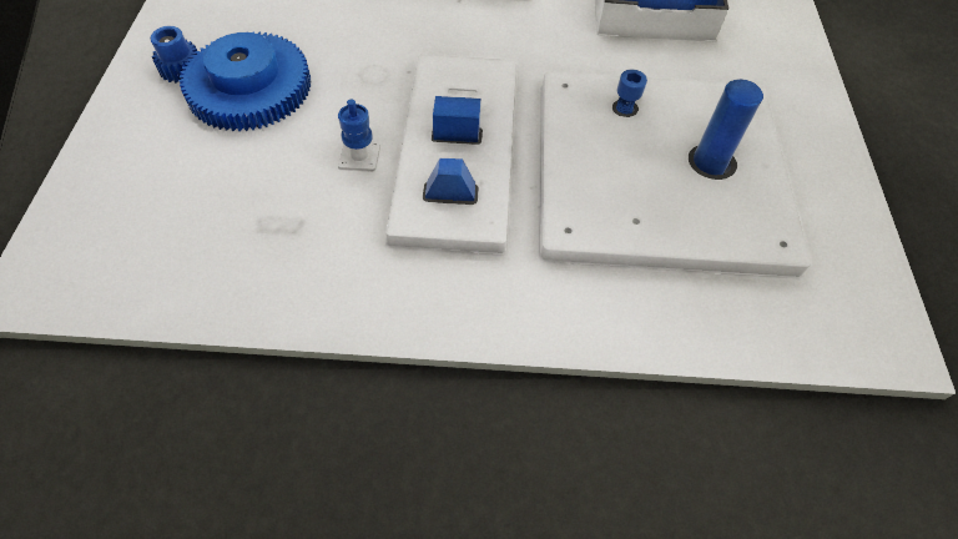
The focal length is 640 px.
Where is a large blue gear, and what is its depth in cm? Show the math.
Location: (208, 89)
Edges: (187, 104), (305, 57)
Size in pixels = sqrt((305 - 187)^2 + (104 - 57)^2) = 127 px
True size ≈ 6.2 cm
Depth = focal length * true size / size in pixels = 640 * 6.2 / 127 = 31.2 cm
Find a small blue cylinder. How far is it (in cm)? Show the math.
Location: (628, 81)
Edges: (622, 113), (636, 69)
Size in pixels = sqrt((636 - 622)^2 + (113 - 69)^2) = 46 px
True size ≈ 2.1 cm
Depth = focal length * true size / size in pixels = 640 * 2.1 / 46 = 29.2 cm
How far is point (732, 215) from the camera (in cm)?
27.9
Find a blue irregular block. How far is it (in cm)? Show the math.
Location: (460, 114)
Edges: (433, 117), (480, 120)
Size in pixels = sqrt((480 - 433)^2 + (120 - 117)^2) = 47 px
True size ≈ 2.1 cm
Depth = focal length * true size / size in pixels = 640 * 2.1 / 47 = 28.6 cm
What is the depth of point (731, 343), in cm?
25.5
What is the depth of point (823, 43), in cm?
35.9
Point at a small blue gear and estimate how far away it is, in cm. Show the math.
Location: (171, 65)
Edges: (155, 66), (184, 38)
Size in pixels = sqrt((184 - 155)^2 + (66 - 38)^2) = 40 px
True size ≈ 2.1 cm
Depth = focal length * true size / size in pixels = 640 * 2.1 / 40 = 33.6 cm
